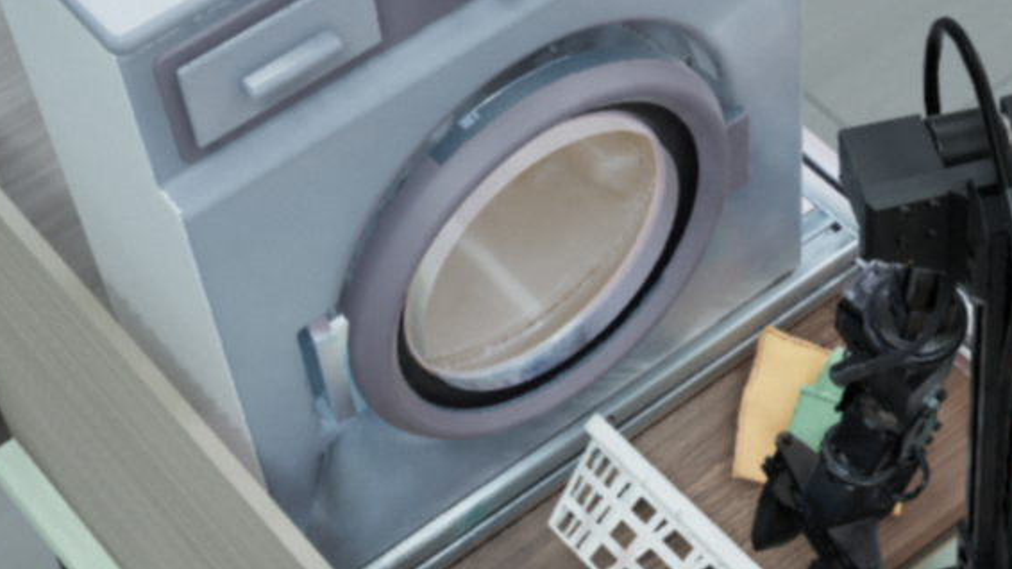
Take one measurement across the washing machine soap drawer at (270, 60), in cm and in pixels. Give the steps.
True size ≈ 9.9 cm
Edges: (187, 109), (373, 1)
Size in the image = √((373 - 187)² + (109 - 1)²) = 215 px
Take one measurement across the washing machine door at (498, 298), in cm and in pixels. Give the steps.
True size ≈ 24.1 cm
Edges: (404, 431), (672, 56)
Size in the image = √((672 - 404)² + (431 - 56)²) = 461 px
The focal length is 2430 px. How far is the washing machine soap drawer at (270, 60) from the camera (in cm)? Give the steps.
Distance = focal length × true size / size in the image = 2430 × 9.9 / 215 = 111.9 cm
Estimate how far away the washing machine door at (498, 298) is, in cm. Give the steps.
Distance = focal length × true size / size in the image = 2430 × 24.1 / 461 = 127.0 cm
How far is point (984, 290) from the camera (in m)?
0.954
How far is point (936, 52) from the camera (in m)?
1.001
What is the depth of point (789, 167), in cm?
141.1
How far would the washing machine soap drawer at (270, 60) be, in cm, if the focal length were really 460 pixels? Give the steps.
Distance = focal length × true size / size in the image = 460 × 9.9 / 215 = 21.2 cm
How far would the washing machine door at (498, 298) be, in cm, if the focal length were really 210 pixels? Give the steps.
Distance = focal length × true size / size in the image = 210 × 24.1 / 461 = 11.0 cm
